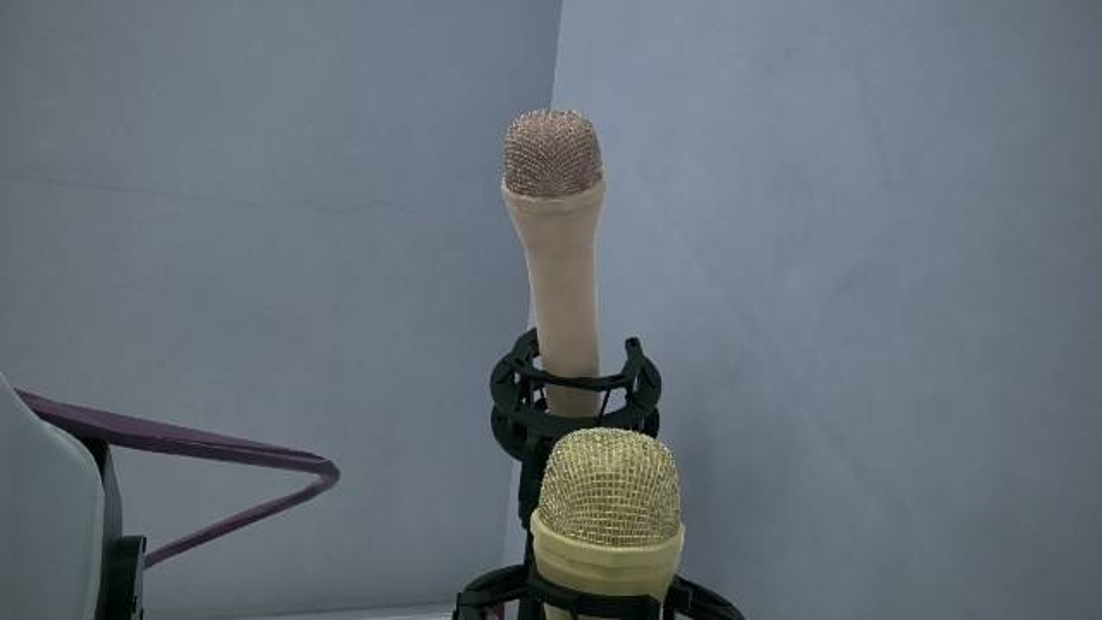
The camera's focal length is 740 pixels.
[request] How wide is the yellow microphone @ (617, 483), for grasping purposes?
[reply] ~50 mm
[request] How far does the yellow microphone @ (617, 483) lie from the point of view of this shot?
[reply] ~227 mm
